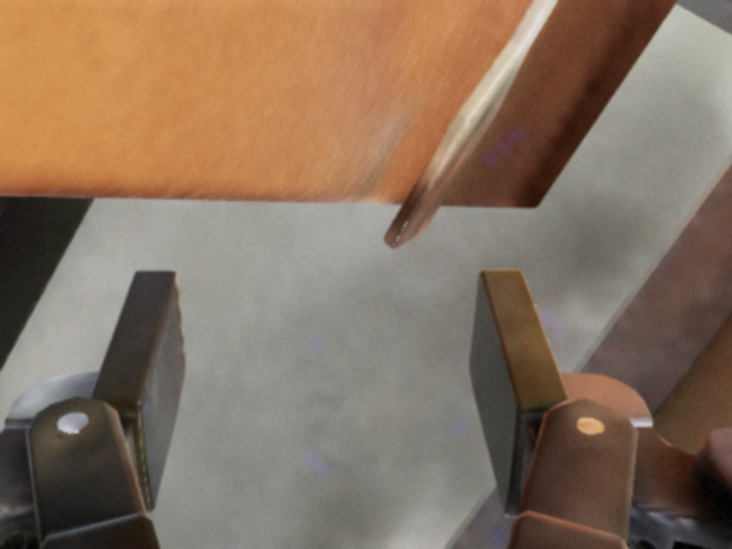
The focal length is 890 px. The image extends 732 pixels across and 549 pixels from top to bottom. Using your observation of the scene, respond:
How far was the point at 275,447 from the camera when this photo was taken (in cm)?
100.2

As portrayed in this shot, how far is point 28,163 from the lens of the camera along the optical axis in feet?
0.186

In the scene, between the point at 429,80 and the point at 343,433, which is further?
the point at 343,433

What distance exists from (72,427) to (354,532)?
91.4cm

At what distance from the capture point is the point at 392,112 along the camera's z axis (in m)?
0.126

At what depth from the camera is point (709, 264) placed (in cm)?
53.5

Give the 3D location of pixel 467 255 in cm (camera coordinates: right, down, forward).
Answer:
(10.5, -2.0, 93.1)

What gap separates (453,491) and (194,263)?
38.4cm

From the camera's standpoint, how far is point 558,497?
0.104m

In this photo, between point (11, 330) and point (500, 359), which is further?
point (11, 330)

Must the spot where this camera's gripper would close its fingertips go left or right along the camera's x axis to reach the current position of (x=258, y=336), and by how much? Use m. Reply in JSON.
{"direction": "left", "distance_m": 0.114}

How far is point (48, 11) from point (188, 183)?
32 mm

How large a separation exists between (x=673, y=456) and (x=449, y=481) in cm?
85.8

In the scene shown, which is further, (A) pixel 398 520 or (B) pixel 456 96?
(A) pixel 398 520

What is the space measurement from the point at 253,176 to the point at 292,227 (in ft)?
2.915

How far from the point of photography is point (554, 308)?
91.2cm

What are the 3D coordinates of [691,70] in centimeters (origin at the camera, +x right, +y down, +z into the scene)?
(31.0, -19.4, 86.4)

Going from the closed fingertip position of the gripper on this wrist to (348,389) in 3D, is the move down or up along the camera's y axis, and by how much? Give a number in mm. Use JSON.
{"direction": "down", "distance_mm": 120}

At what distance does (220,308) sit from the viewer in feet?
3.305

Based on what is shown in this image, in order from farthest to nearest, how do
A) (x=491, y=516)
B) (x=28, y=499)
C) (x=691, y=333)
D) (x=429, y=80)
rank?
(x=491, y=516)
(x=691, y=333)
(x=429, y=80)
(x=28, y=499)

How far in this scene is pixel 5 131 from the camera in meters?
0.053

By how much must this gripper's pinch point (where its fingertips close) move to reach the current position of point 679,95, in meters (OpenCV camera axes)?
(0.307, -0.178, 0.707)

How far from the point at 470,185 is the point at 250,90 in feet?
0.517

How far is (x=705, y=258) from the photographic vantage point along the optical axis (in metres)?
0.536

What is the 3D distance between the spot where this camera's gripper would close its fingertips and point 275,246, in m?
0.830

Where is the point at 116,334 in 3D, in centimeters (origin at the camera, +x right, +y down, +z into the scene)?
(-3.8, 0.9, 13.3)

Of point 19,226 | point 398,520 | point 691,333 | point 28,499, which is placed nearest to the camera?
point 28,499
